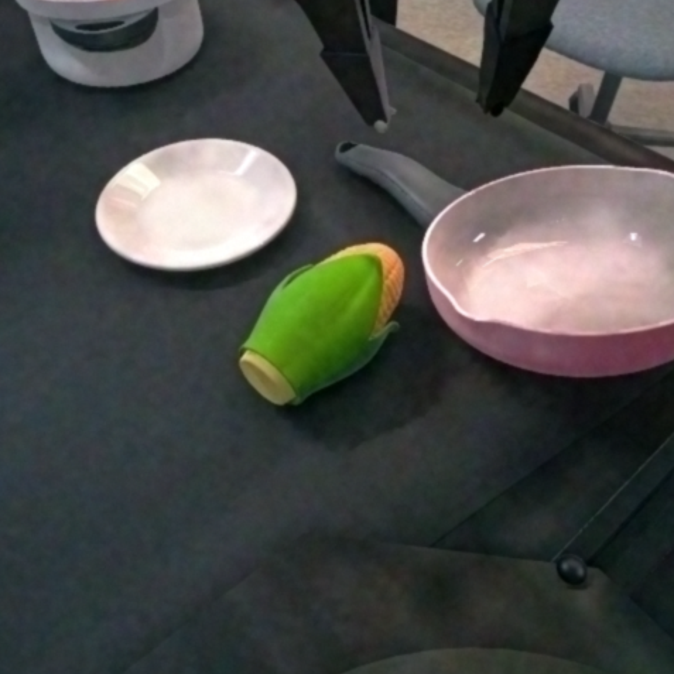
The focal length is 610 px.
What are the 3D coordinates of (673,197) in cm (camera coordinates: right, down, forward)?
(13.7, -5.7, 25.2)

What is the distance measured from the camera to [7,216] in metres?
0.30

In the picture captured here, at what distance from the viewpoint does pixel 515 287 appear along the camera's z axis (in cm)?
26.4

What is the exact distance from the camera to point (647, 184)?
0.26 metres

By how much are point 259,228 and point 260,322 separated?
85 mm

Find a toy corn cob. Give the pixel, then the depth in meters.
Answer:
(335,339), 0.209 meters

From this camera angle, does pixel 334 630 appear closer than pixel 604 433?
Yes

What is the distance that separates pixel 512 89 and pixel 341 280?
0.265 ft

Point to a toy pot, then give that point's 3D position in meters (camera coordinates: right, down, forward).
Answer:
[72,30], at (-0.148, -0.172, 0.329)

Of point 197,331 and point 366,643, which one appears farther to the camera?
point 197,331

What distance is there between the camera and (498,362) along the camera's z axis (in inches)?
9.70

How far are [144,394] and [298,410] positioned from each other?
62 millimetres

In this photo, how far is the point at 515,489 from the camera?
0.703ft

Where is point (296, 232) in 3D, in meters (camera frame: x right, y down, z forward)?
(-0.020, -0.051, 0.295)

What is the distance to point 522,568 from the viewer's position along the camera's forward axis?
177mm

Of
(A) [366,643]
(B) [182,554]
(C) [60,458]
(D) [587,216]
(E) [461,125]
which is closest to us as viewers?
(A) [366,643]

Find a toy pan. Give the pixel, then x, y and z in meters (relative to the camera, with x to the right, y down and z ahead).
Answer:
(643, 263), at (0.128, -0.031, 0.259)

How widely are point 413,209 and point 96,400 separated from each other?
163 millimetres

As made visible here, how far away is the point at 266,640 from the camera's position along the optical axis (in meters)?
0.17

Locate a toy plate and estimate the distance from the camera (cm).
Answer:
(185, 208), 30.2 cm

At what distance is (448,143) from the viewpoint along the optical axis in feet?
1.11
